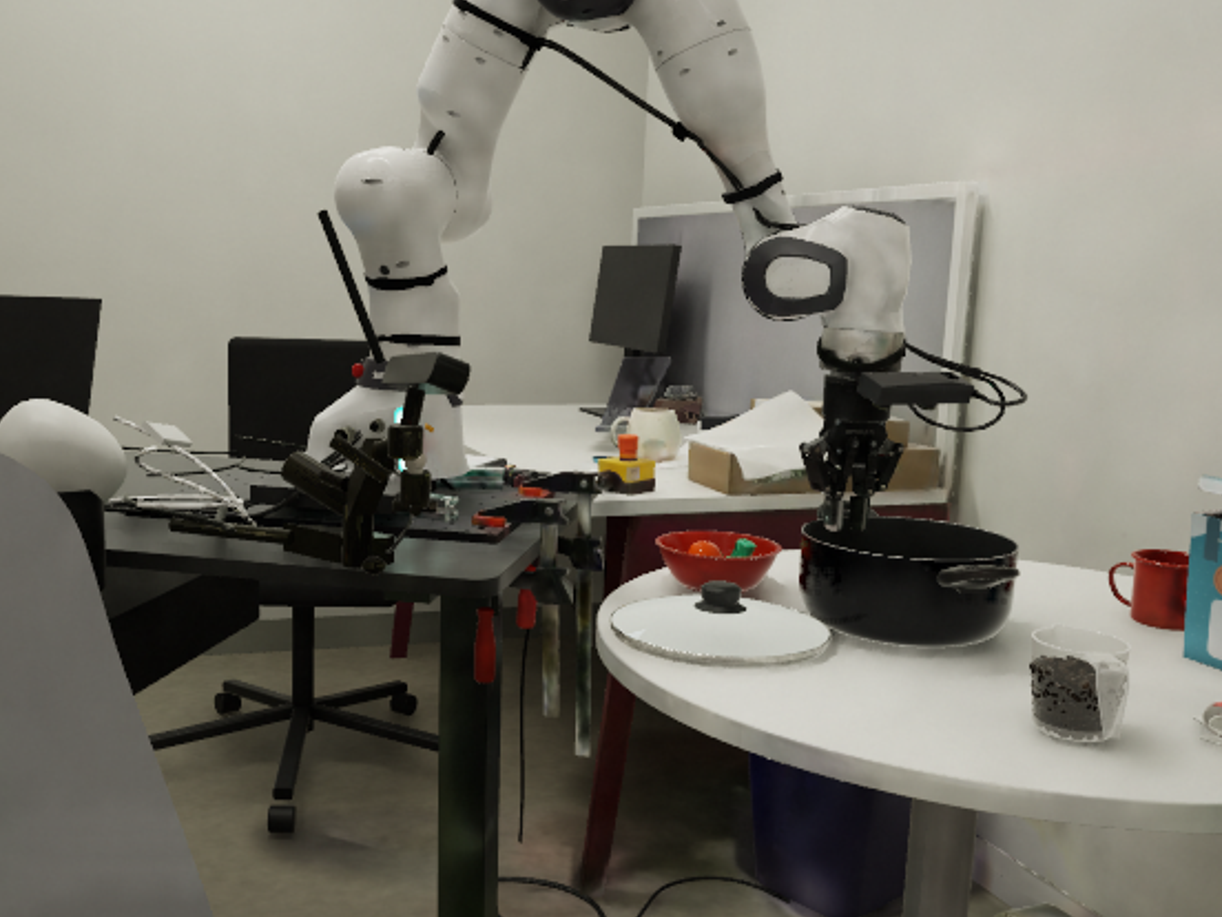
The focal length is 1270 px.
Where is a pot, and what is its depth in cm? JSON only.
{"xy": [939, 588], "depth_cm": 136.1}
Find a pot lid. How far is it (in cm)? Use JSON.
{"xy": [731, 616], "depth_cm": 138.4}
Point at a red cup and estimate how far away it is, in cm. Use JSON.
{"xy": [1165, 592], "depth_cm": 149.9}
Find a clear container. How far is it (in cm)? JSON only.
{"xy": [1061, 661], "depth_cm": 111.8}
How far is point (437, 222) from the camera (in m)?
1.476
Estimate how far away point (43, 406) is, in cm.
124.3
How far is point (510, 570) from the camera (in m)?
1.307
